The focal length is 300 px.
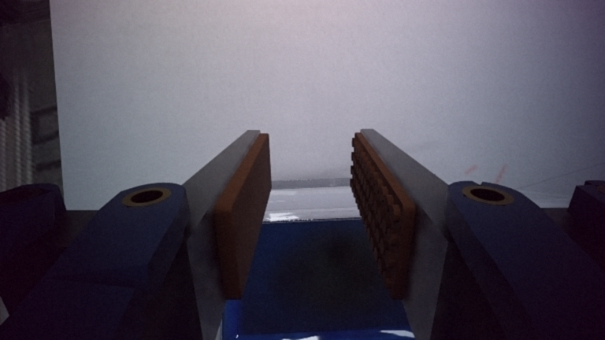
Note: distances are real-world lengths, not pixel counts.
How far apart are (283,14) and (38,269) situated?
0.239 meters

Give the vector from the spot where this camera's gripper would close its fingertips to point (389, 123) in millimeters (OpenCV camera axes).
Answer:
(58, -30, 107)

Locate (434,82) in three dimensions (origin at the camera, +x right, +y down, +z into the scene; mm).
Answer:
(96, -64, 217)

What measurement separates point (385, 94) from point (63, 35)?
25.1 centimetres

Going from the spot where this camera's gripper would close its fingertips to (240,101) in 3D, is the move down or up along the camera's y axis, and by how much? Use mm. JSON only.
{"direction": "up", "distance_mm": 46}

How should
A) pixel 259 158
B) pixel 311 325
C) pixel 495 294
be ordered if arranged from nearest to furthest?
pixel 495 294 < pixel 259 158 < pixel 311 325

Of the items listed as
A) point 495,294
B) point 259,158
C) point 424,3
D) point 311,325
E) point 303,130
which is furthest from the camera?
point 424,3

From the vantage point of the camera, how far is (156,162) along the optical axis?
20.3 centimetres

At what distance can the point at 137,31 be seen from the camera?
0.761 ft

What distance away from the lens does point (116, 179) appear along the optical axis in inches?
7.88

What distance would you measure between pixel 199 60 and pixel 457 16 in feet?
0.662

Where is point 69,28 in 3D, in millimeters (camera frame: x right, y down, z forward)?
(-182, -111, 233)

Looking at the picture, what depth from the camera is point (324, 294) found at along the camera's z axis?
6.42 inches

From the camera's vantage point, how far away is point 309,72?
220 millimetres

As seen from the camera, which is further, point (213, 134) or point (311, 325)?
point (213, 134)

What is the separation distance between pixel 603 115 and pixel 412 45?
0.140 meters

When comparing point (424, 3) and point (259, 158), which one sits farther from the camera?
point (424, 3)

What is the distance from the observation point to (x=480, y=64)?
0.722 feet

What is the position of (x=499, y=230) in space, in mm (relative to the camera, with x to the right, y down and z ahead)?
(21, 6, 31)

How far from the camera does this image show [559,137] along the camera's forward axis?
0.670 feet

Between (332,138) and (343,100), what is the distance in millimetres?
31

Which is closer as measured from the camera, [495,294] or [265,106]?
[495,294]

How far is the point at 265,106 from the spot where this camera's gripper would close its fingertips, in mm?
124

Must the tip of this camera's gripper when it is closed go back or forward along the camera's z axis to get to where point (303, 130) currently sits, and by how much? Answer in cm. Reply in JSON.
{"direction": "forward", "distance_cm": 10.7}

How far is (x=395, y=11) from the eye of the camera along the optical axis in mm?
234

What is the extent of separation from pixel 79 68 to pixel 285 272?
21.5 centimetres

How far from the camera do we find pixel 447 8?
0.234 metres
